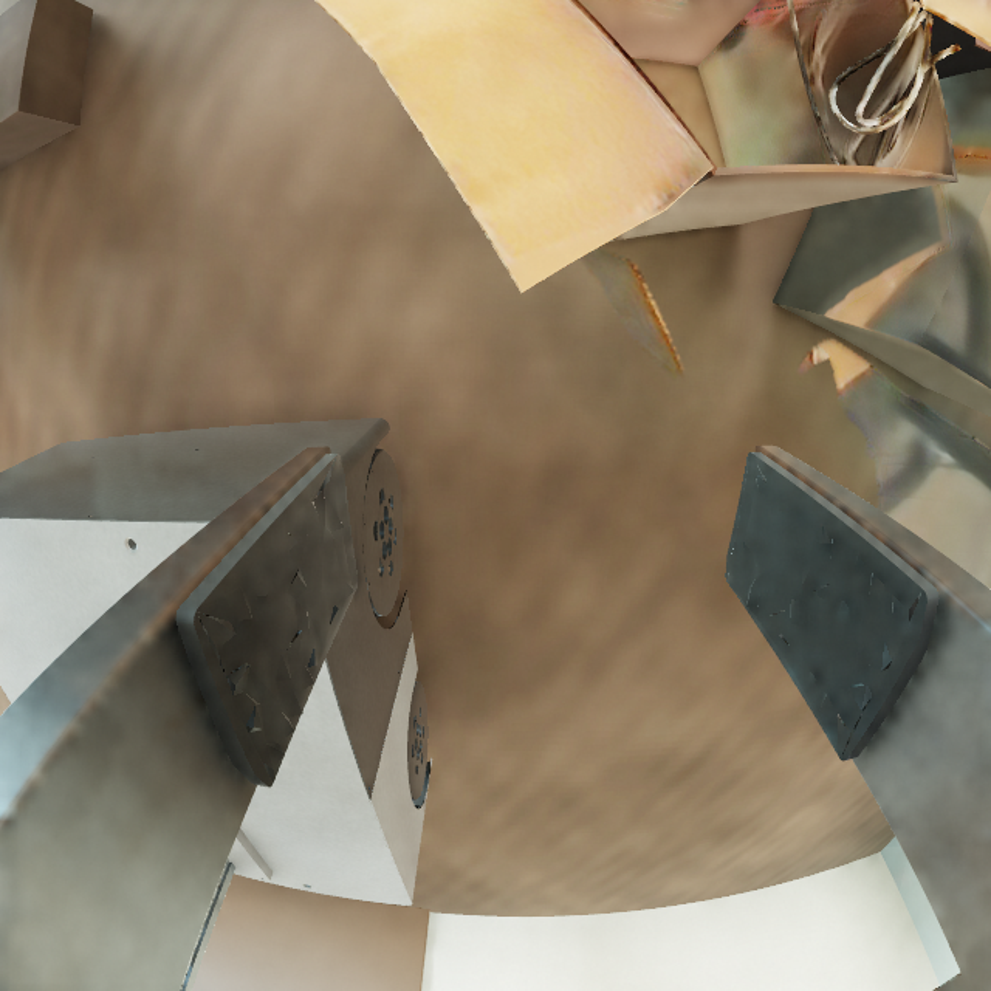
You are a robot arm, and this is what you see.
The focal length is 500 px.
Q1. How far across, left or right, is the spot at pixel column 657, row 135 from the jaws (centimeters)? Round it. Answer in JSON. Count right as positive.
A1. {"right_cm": 6}

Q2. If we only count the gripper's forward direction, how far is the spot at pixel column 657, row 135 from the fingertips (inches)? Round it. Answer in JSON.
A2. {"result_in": 6}

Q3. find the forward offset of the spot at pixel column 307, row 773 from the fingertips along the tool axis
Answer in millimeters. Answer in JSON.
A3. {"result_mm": 183}

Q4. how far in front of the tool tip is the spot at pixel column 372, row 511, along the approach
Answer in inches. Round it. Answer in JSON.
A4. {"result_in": 14}

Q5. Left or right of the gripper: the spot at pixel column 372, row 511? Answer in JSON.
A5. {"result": "left"}

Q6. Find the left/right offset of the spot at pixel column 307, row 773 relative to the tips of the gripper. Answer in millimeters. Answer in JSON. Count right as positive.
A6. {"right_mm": -181}

